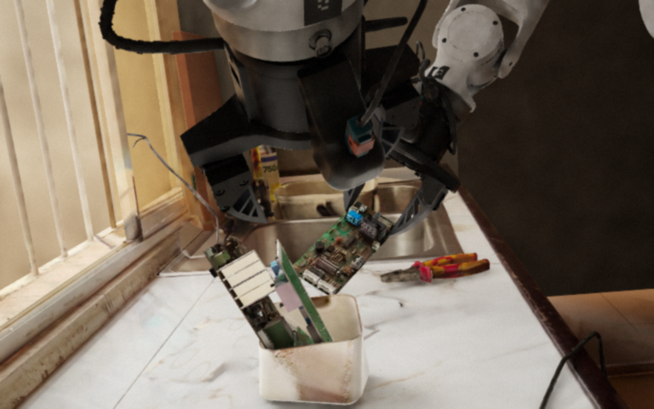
Query: distance camera the black cord located at 574,351
Round it.
Result: 0.67 meters
Query: distance camera the white plastic container located at 340,379
Round it.
Result: 0.61 meters
Query: distance camera the green circuit board located at 283,284
Round it.
Result: 0.59 meters
Query: distance camera the spot at 3,336
Round it.
Result: 0.72 meters
